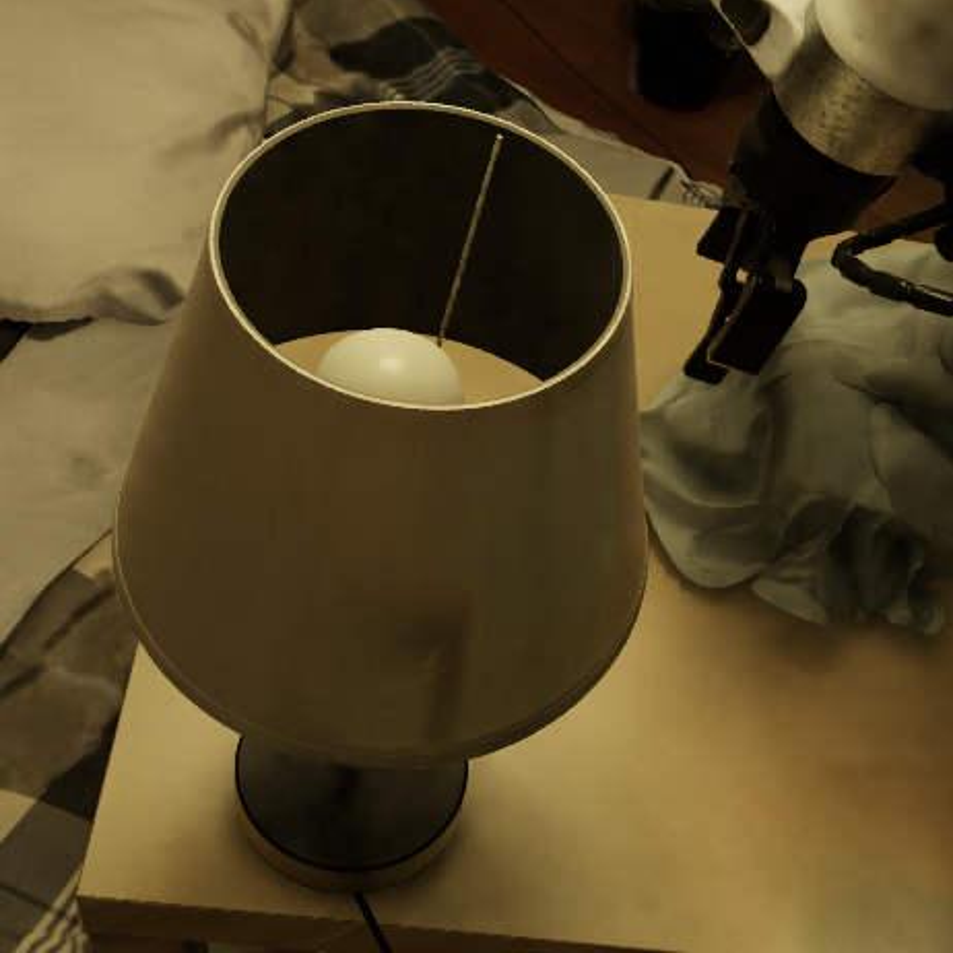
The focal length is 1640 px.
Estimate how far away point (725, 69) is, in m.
2.81
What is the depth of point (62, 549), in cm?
138.0
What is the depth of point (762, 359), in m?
0.83
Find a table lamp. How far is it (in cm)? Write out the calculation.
Location: (395, 630)
Edge pixels: (144, 415), (645, 585)
Size in pixels = sqrt((645 - 144)**2 + (585 - 415)**2) = 529 px
Real size ~ 20.6 cm
Depth = focal length * real size / size in pixels = 1640 * 20.6 / 529 = 63.9 cm
